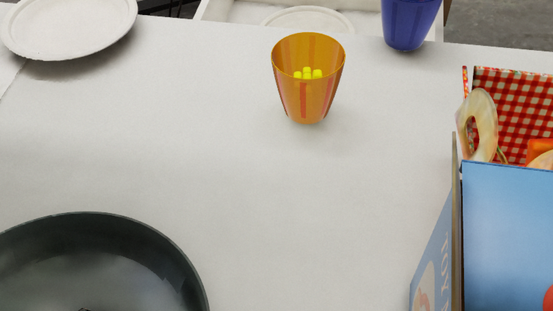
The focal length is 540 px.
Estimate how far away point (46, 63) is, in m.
0.700
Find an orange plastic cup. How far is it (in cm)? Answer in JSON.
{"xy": [294, 99], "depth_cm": 57.6}
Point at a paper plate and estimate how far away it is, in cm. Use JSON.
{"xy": [99, 7], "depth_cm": 75.4}
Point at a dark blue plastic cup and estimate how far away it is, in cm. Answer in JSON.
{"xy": [415, 11], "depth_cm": 62.9}
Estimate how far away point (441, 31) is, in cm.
82.1
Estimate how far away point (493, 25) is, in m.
2.140
